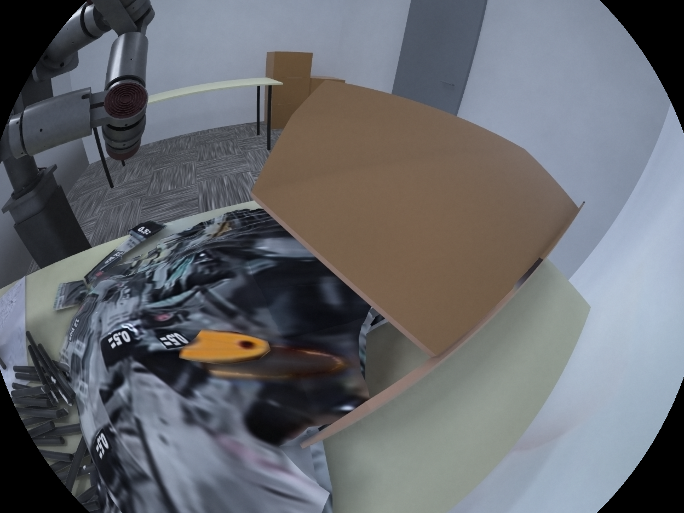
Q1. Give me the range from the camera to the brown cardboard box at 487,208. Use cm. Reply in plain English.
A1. Estimated at 18.1 centimeters.

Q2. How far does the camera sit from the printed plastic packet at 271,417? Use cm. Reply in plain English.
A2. About 16.4 centimeters.

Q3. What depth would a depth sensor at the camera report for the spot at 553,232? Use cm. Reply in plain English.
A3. 21.4 centimeters.

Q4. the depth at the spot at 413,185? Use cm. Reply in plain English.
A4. 16.0 centimeters or so.

